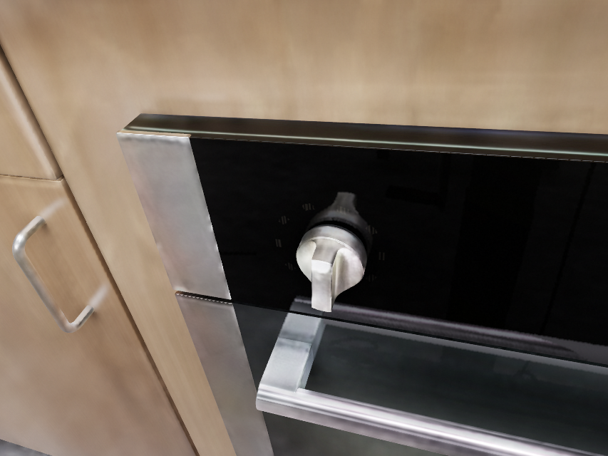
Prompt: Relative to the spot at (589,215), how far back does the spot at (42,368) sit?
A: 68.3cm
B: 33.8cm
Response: B

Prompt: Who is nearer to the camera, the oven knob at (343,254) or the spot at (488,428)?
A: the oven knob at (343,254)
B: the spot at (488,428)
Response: A

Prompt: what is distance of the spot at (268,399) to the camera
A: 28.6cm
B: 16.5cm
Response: A

